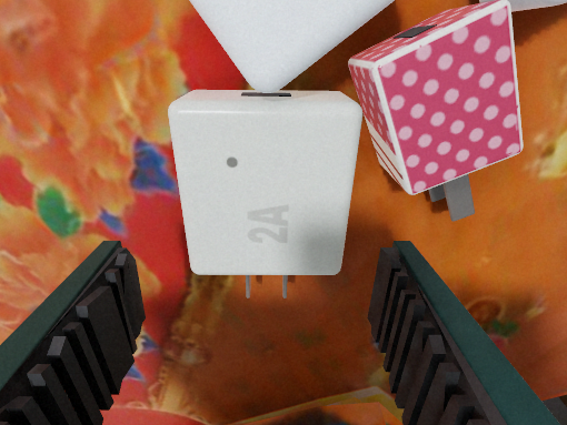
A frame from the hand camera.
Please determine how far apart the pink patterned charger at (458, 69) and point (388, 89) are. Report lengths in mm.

14 millimetres

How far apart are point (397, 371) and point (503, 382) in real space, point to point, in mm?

24 millimetres

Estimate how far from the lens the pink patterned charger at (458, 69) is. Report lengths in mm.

67 millimetres

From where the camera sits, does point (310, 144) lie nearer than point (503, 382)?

no

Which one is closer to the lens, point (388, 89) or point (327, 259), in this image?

point (388, 89)

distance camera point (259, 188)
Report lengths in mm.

79 millimetres

